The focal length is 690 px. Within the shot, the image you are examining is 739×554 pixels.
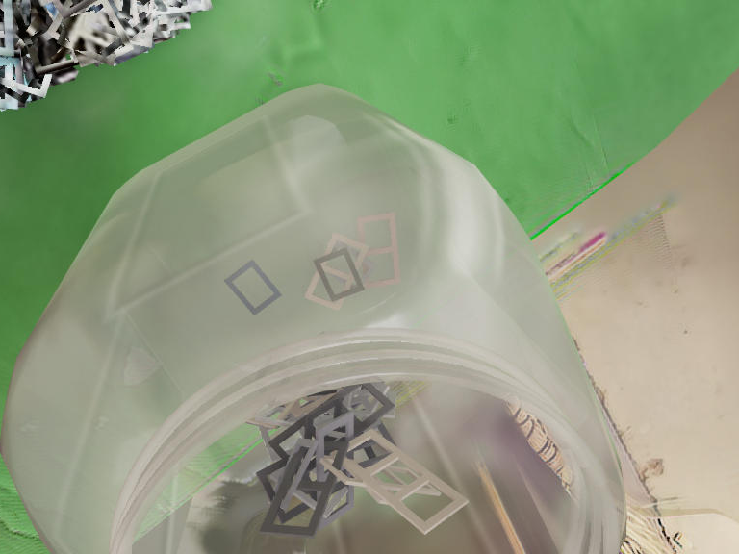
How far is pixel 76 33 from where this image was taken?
230 mm

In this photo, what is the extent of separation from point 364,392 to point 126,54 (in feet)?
0.467

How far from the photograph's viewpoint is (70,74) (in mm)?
238

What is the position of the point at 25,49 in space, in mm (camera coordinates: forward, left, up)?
(230, 117, 77)

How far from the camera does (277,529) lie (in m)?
0.169

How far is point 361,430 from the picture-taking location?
200 mm

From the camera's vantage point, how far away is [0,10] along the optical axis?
0.737 feet

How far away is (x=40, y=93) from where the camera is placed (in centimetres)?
23.5

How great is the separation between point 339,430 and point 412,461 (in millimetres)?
27

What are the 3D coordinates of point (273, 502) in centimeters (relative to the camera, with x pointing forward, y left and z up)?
(17.7, 2.5, -5.8)

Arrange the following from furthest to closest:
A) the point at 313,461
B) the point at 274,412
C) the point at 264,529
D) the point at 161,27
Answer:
the point at 161,27, the point at 274,412, the point at 313,461, the point at 264,529

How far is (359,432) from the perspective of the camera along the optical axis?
0.200 m

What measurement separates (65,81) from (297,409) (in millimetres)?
141

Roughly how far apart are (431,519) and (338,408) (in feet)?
0.159

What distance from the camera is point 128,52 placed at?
0.237m

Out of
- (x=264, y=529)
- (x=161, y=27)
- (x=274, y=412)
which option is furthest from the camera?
(x=161, y=27)

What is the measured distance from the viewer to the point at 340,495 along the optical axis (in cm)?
19.3

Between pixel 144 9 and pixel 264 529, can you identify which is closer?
pixel 264 529

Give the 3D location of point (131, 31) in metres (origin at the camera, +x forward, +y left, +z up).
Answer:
(0.233, 0.082, 0.084)

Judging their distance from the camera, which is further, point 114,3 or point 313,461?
point 114,3

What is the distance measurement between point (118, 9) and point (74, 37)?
0.018m

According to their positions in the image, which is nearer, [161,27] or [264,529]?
[264,529]
